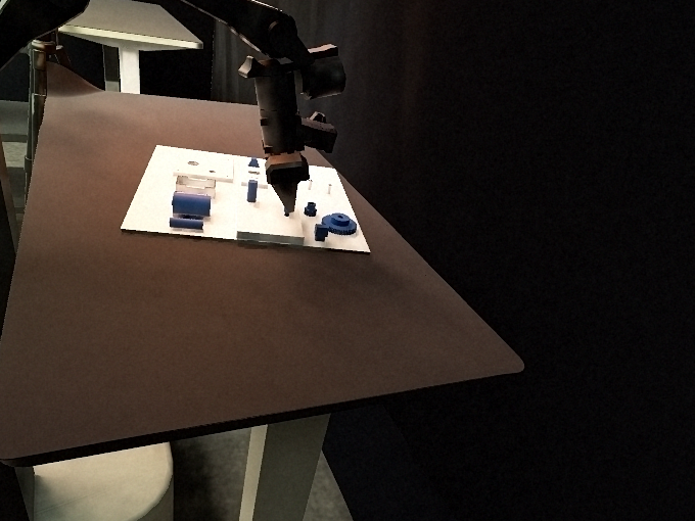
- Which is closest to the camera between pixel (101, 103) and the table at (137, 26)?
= pixel (101, 103)
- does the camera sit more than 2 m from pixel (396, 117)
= No
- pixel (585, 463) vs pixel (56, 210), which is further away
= pixel (585, 463)
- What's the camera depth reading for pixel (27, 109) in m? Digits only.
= 2.1
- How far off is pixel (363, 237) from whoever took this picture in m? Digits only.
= 0.9
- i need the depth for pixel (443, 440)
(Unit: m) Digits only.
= 1.4
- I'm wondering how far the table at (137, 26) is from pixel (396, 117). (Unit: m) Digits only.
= 1.5
